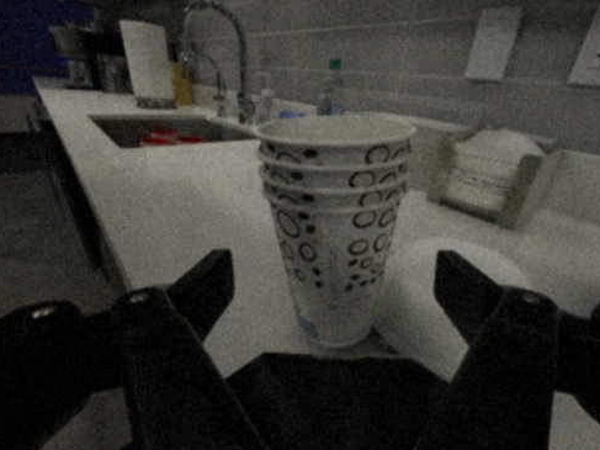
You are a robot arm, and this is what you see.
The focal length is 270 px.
Operator: How much distance separates the camera from the napkin holder at (529, 180)? Report lengths in millimeters.
Robot: 329 mm
Operator: Relative to the camera, is the napkins at (472, 176) nearer than pixel (60, 173)?
Robot: Yes
Operator: Give the depth of pixel (499, 208) relative to the camera. Report lengths in millimeters.
Robot: 369 mm
